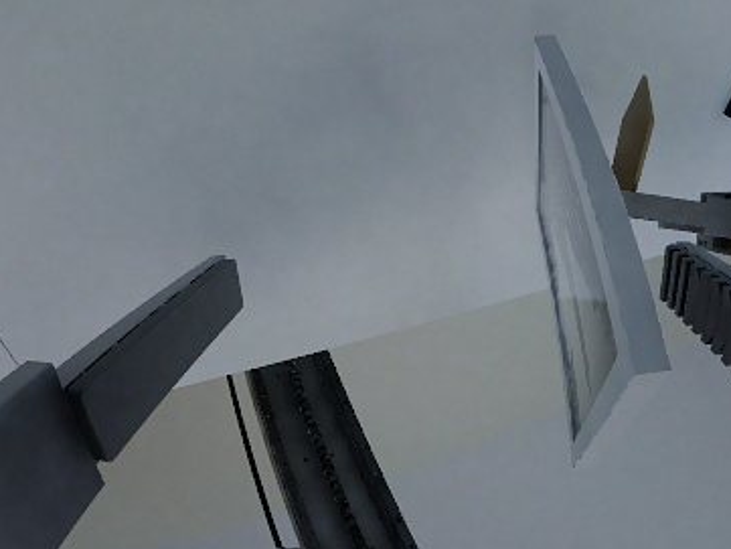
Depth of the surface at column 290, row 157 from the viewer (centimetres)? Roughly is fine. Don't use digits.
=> Thirty-one centimetres.
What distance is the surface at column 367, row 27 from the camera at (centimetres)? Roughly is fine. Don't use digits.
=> Twenty-six centimetres.
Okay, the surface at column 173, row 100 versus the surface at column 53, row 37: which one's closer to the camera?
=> The surface at column 53, row 37.
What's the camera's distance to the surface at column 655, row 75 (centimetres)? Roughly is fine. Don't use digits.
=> Thirty-six centimetres.
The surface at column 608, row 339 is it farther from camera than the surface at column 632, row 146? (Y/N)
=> N.
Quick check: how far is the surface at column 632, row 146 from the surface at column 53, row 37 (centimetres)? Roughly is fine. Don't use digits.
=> Thirty-one centimetres.
